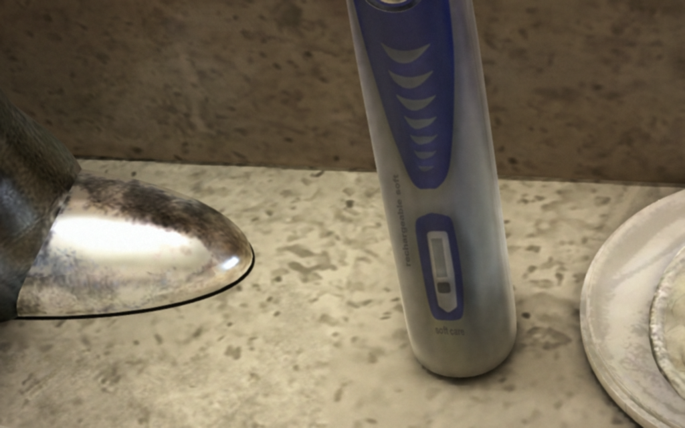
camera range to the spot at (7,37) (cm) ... 39.0
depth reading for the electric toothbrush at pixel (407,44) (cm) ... 26.1
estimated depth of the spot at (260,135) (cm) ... 39.3
